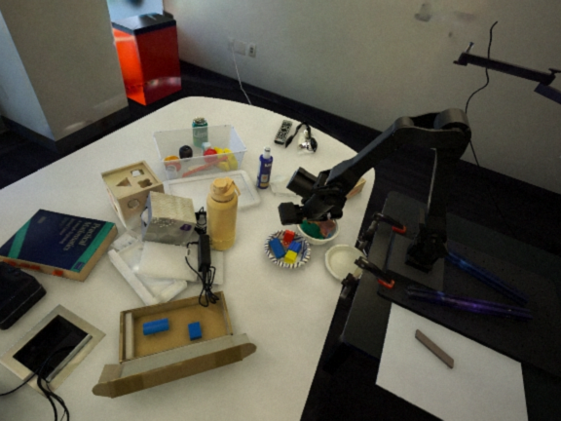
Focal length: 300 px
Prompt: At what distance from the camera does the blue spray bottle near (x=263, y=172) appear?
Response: roughly 1143 millimetres

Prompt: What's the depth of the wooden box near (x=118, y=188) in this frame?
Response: roughly 913 millimetres

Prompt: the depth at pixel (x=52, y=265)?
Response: roughly 798 millimetres

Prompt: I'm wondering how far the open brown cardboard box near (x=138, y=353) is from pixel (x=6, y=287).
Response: roughly 359 millimetres

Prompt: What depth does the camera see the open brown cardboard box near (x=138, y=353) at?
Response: roughly 727 millimetres

